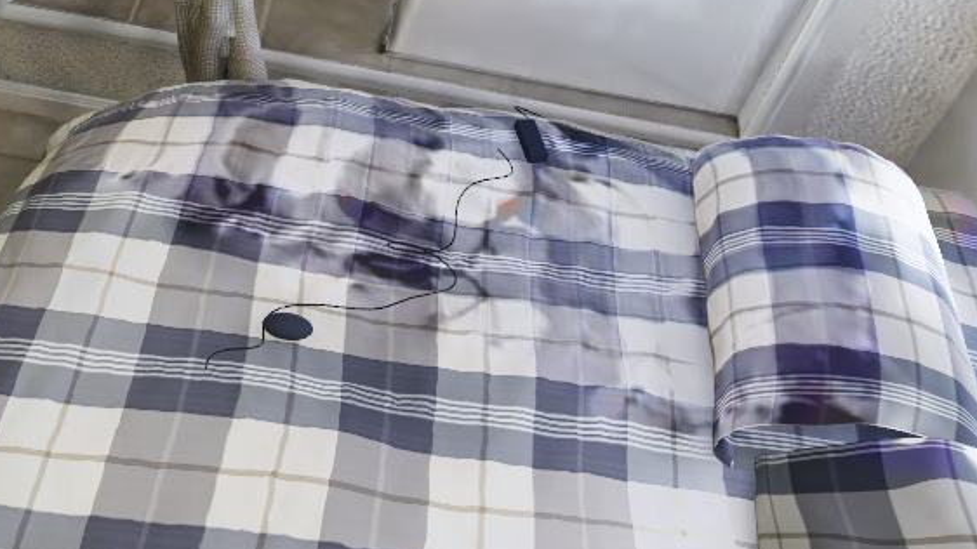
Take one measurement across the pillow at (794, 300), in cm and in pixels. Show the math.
True size ≈ 42.5 cm
Endpoints: (707, 307), (950, 288)
Size in the image = √((950 - 707)² + (307 - 288)²) = 244 px
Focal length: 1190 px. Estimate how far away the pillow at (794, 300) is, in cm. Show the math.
Distance = focal length × true size / size in the image = 1190 × 42.5 / 244 = 207.3 cm
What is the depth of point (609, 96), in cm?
298.0
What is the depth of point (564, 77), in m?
2.95
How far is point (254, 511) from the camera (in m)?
1.72
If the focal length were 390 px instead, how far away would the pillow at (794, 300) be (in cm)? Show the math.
Distance = focal length × true size / size in the image = 390 × 42.5 / 244 = 67.9 cm
